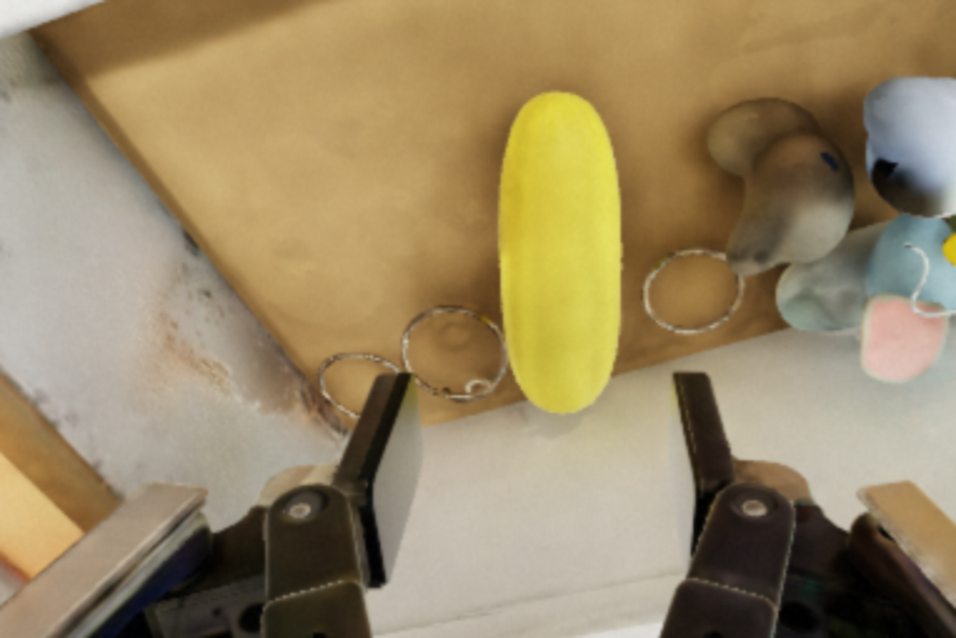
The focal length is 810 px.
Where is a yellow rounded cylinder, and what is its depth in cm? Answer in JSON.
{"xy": [541, 181], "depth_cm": 18.6}
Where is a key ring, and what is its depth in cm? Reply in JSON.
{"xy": [469, 394], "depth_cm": 26.0}
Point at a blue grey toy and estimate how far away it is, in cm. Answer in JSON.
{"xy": [882, 258], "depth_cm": 20.0}
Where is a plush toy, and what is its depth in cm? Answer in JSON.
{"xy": [919, 143], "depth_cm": 16.8}
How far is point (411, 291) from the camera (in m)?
0.236
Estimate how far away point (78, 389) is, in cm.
17.4
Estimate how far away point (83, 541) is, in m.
0.105
